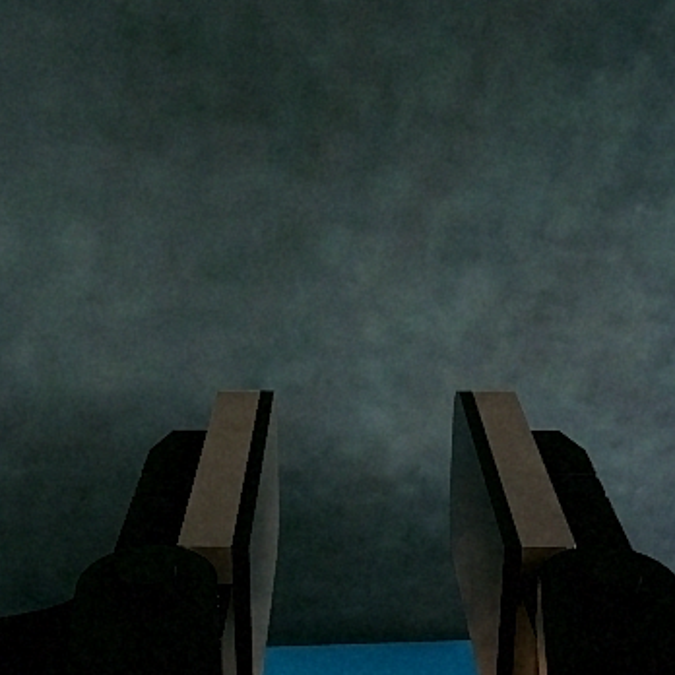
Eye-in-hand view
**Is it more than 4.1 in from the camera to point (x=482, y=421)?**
Yes.

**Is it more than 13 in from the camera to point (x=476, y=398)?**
No.

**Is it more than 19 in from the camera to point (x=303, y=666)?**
No.

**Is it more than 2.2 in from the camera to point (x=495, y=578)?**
Yes.

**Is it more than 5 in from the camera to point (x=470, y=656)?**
Yes.

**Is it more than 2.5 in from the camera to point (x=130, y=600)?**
Yes.

